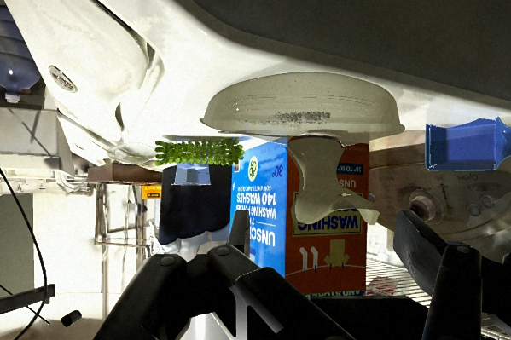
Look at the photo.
So is the spot at (x=465, y=54) left of the fingers, or right of them?
Answer:
right
So is the green brush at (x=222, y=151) left of the fingers, or right of them?
Answer:
left
So is the blue scoop at (x=442, y=146) left of the fingers, or right of them?
Answer:
right
So is the clear plastic dustpan at (x=328, y=105) left of the fingers, or right of them?
Answer:
right
So is the spot at (x=335, y=289) left of the fingers, or right of them?
Answer:
right
So is the spot at (x=461, y=92) left of the fingers, or right of them?
Answer:
right
What's the approach-axis offset to the blue scoop at (x=442, y=146) from the fingertips?
Answer:
10.5 inches
